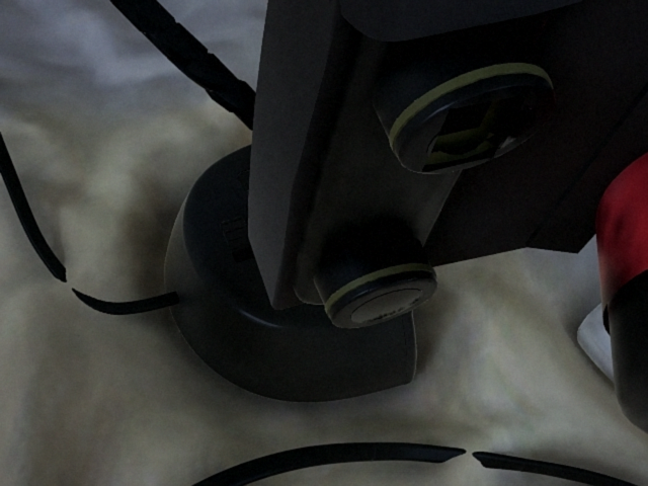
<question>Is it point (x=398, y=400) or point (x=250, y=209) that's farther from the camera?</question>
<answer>point (x=398, y=400)</answer>
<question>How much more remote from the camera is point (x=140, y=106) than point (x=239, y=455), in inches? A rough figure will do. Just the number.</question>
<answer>4</answer>
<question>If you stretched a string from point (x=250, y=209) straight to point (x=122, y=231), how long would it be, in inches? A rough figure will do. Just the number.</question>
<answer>5</answer>
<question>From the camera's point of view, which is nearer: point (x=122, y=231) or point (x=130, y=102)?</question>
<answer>point (x=122, y=231)</answer>
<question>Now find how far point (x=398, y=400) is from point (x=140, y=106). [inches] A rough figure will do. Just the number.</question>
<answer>6</answer>
